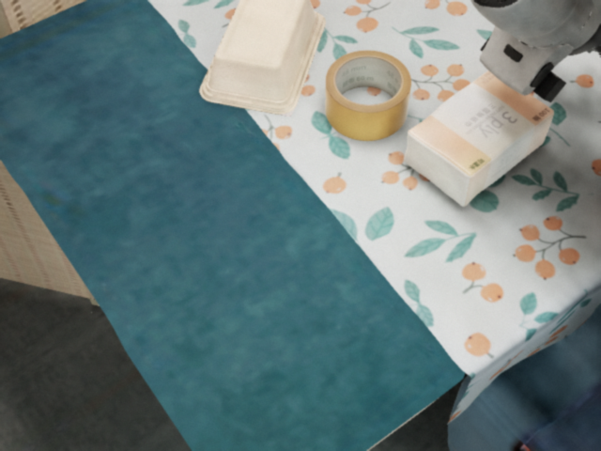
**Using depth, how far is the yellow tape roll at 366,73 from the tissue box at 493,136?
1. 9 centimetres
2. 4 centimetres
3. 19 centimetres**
3.

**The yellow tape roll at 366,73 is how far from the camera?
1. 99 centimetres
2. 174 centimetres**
1.

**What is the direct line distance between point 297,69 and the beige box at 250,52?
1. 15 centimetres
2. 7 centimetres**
2.

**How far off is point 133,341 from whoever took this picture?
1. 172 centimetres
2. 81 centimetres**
2.

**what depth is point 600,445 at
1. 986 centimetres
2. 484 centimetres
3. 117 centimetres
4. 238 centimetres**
3.

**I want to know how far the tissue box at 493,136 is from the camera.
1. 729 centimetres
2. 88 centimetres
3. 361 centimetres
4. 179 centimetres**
2.

